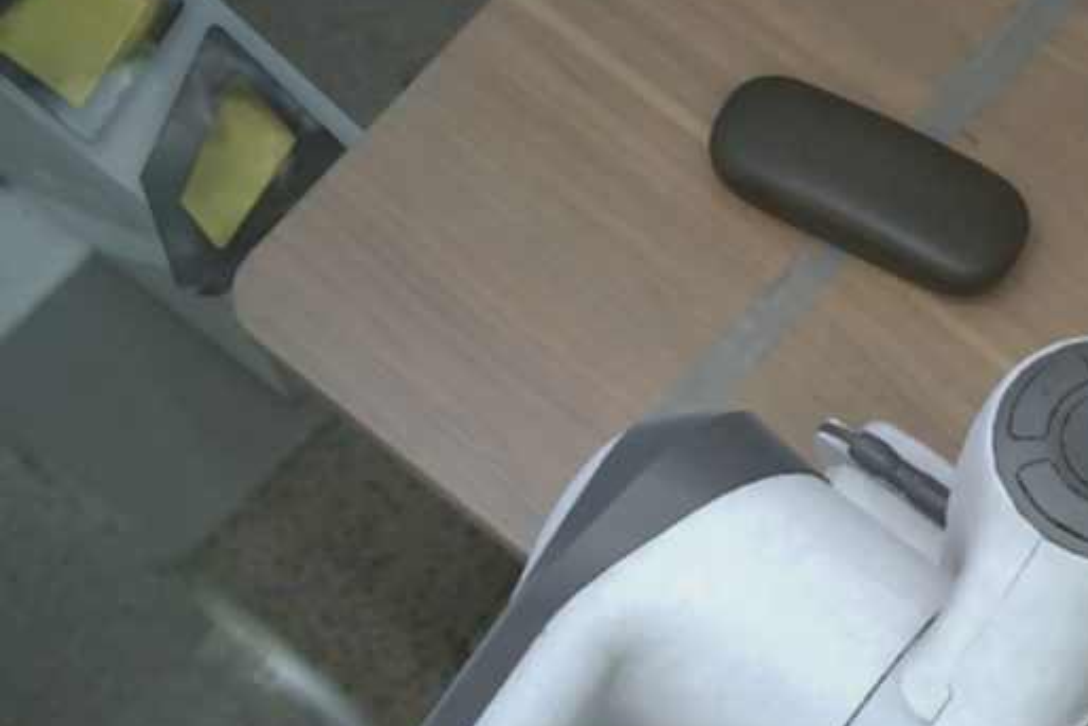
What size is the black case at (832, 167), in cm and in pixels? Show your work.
Physical size: about 16.4 cm
Edge pixels: (717, 112), (1019, 258)
Size in pixels = sqrt((1019 - 717)^2 + (258 - 112)^2) = 335 px
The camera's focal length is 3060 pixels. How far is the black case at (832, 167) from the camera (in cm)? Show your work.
Distance = focal length * physical size / size in pixels = 3060 * 16.4 / 335 = 149.8 cm
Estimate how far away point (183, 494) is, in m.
2.372
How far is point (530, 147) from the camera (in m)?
1.517
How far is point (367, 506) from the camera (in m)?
2.368
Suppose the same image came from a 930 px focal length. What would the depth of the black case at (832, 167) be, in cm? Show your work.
Distance = focal length * physical size / size in pixels = 930 * 16.4 / 335 = 45.5 cm
